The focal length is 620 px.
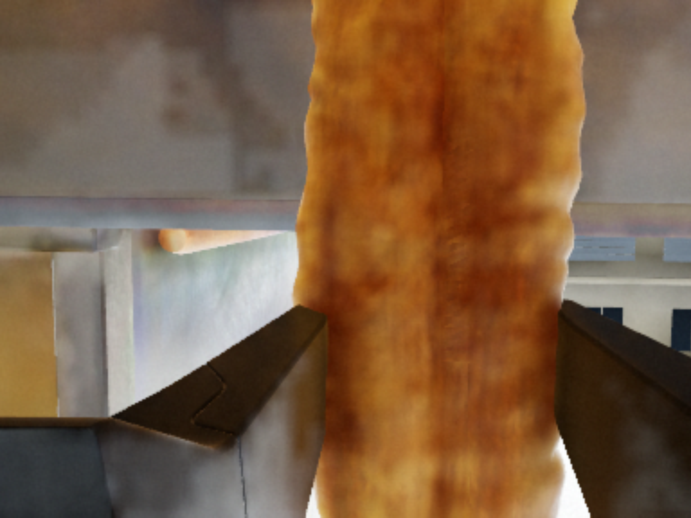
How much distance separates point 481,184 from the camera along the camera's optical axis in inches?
3.61

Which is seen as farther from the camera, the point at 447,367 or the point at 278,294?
the point at 278,294

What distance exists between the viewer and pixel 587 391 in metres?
0.086

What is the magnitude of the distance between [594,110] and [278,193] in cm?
11.6

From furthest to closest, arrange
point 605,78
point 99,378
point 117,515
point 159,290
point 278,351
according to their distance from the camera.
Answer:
1. point 159,290
2. point 99,378
3. point 605,78
4. point 278,351
5. point 117,515

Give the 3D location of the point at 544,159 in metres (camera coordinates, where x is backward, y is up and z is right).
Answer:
(-0.091, 0.015, 0.030)

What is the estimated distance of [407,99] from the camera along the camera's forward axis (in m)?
0.094

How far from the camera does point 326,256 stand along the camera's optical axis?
9.7 cm

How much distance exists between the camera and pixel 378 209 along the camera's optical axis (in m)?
0.093

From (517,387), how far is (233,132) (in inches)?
6.50

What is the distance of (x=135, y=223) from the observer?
23.7 centimetres

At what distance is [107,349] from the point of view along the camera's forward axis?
0.892 ft

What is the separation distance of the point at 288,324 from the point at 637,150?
6.61 inches

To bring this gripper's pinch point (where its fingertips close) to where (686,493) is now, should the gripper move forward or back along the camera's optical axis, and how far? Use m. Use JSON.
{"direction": "back", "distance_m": 0.047}

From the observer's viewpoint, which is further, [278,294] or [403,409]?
[278,294]

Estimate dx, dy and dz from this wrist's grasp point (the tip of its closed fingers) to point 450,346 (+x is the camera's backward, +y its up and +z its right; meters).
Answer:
(0.014, -0.001, 0.000)

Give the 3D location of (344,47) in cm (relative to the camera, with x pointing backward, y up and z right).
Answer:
(-9.8, 3.3, 0.0)

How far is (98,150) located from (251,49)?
0.068 metres

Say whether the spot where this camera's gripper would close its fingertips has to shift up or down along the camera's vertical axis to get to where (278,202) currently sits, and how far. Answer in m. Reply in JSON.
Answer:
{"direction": "up", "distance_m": 0.033}

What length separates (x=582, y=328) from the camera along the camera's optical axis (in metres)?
0.089

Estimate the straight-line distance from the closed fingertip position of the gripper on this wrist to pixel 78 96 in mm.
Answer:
186

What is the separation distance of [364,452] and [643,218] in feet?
0.524

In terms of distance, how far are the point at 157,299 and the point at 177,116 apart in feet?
0.522

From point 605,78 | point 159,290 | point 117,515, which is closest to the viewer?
point 117,515

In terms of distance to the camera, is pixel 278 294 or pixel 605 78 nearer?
pixel 605 78

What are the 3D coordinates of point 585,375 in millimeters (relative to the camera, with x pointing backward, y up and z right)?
(-87, -17, 34)

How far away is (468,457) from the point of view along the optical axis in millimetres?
94
